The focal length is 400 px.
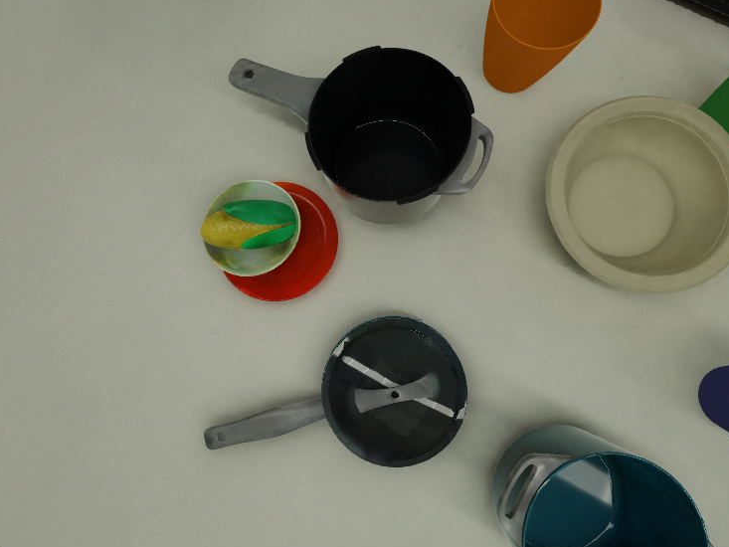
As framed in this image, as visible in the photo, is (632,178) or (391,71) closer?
(391,71)

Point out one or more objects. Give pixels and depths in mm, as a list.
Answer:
- toy food (266, 229): 313 mm
- beige round dish (623, 171): 356 mm
- frying pan (312, 413): 317 mm
- black saucepan (369, 103): 346 mm

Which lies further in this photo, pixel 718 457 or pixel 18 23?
pixel 18 23

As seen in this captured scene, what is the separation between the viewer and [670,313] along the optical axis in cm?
34.3

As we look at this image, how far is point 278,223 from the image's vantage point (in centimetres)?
31.4

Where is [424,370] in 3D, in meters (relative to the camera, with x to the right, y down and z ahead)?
(0.045, 0.073, 0.304)

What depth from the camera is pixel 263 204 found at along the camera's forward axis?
12.43 inches

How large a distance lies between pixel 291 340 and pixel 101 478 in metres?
0.20

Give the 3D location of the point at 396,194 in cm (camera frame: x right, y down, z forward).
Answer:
(2.8, -7.0, 35.8)

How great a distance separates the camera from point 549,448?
284 millimetres

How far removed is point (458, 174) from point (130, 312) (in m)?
0.30

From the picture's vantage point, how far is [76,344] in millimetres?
354

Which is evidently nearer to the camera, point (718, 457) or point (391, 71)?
point (391, 71)

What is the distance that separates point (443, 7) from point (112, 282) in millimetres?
395

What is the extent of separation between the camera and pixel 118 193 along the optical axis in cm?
36.8

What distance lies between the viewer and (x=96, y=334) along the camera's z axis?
0.35 m

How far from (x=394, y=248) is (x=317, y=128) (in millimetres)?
118

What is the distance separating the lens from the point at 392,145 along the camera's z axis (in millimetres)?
364
